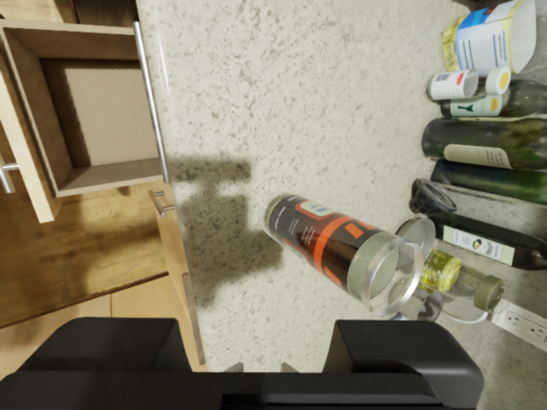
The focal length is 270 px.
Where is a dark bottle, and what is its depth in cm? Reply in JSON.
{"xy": [445, 225], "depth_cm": 60.8}
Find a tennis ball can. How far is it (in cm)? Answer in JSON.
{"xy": [347, 241], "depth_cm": 25.7}
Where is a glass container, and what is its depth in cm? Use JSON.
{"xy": [455, 276], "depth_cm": 59.5}
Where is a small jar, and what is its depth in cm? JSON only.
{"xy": [467, 86], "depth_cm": 45.5}
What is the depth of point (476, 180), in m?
0.530
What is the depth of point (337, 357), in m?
0.048
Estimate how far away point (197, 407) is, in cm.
3.2
